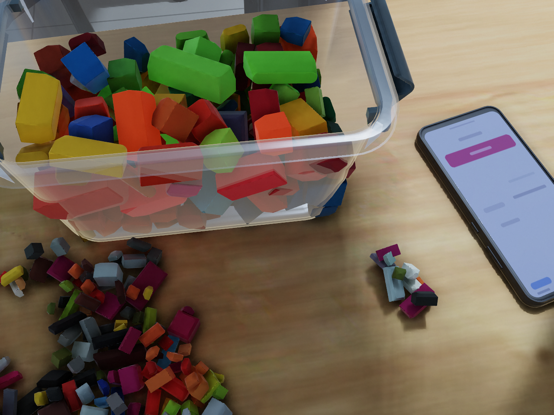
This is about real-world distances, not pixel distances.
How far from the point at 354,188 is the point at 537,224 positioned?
14.0 cm

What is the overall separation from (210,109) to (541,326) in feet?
0.894

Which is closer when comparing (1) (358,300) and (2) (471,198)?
(1) (358,300)

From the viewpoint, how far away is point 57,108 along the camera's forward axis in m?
0.358

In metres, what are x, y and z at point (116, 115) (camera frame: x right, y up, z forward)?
(-0.099, 0.057, 0.356)

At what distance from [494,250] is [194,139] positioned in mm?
231

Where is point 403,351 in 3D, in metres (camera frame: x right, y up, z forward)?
(0.086, -0.098, 0.393)

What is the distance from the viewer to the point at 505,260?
41.9 cm

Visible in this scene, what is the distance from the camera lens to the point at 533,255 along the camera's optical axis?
1.380ft

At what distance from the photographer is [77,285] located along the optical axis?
40.2cm

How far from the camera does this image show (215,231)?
1.434 feet

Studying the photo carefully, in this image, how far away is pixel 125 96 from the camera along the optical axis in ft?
1.162

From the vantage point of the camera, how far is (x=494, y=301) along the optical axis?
412 mm

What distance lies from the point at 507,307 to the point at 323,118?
18.8cm

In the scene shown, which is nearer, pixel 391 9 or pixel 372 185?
pixel 372 185

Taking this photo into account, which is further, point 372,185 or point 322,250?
point 372,185

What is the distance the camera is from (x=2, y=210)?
1.452ft

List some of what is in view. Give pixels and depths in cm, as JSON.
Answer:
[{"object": "phone", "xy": [471, 155], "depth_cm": 46.6}, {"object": "large green brick", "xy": [163, 62], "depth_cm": 39.8}, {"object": "yellow brick", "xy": [39, 90], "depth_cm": 35.0}]
